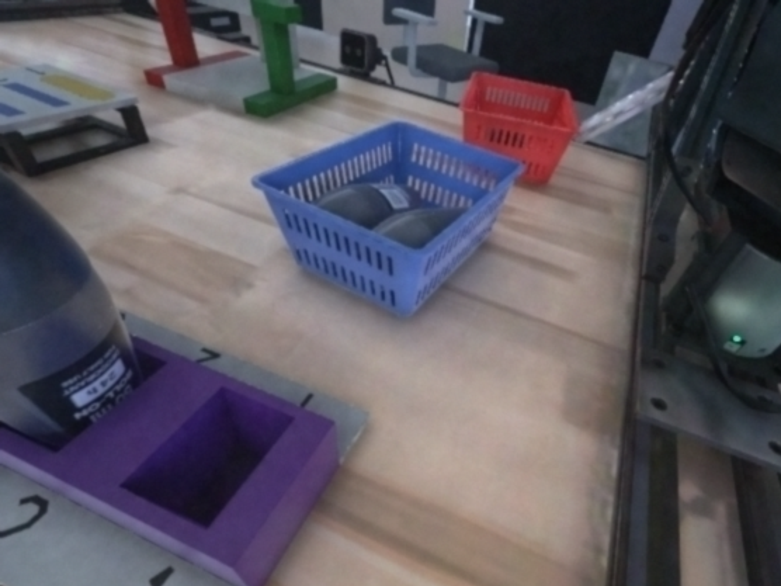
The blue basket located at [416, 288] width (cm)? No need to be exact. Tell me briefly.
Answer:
The blue basket located at [416, 288]: about 13 cm.
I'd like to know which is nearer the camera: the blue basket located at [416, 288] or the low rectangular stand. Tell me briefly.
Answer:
the blue basket
